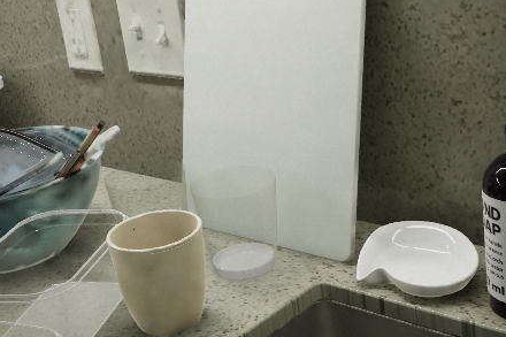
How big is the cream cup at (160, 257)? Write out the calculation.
Physical span: about 12.2 cm
Opposite edges: (149, 213), (179, 333)
Apparent span = sqrt((179 - 149)^2 + (333 - 213)^2) = 124 px
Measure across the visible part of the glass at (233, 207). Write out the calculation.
Physical span: about 12.5 cm
Opposite edges: (232, 166), (236, 280)
Apparent span = sqrt((236 - 232)^2 + (280 - 166)^2) = 114 px
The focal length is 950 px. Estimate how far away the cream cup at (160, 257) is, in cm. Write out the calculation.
Depth = focal length * physical span / apparent span = 950 * 12.2 / 124 = 93.5 cm
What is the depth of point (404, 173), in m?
1.015
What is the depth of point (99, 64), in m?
1.303
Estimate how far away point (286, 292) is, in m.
0.943
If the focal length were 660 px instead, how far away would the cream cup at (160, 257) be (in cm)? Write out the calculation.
Depth = focal length * physical span / apparent span = 660 * 12.2 / 124 = 64.9 cm
